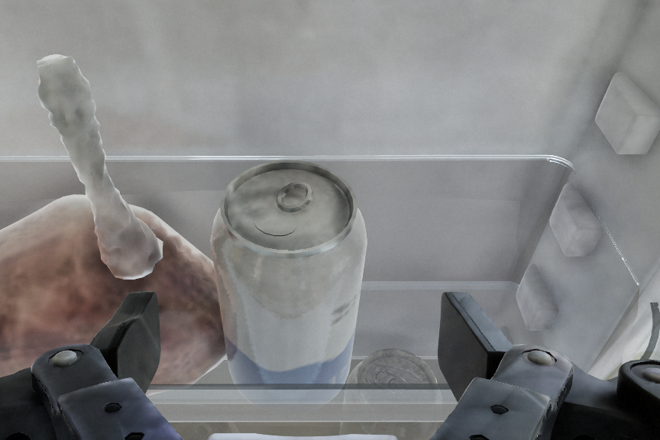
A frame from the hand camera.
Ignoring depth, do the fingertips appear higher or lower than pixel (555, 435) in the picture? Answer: The fingertips are higher in the picture.
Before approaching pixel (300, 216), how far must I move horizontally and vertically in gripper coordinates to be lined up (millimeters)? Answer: Move the gripper 2 millimeters right and 15 millimeters up.
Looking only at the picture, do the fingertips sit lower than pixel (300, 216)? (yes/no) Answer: Yes.
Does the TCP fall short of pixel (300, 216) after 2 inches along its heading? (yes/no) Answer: Yes
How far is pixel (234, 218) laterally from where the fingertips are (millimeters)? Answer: From here, 23 millimeters left.
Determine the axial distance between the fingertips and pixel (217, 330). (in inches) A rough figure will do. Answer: Pixel (217, 330): 5 inches.
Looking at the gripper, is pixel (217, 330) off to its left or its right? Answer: Pixel (217, 330)? left.
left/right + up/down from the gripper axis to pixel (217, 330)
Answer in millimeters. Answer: Shift 39 millimeters left and 57 millimeters down.
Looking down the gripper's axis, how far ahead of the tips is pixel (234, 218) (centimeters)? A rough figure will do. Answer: I'd say 6 centimeters.
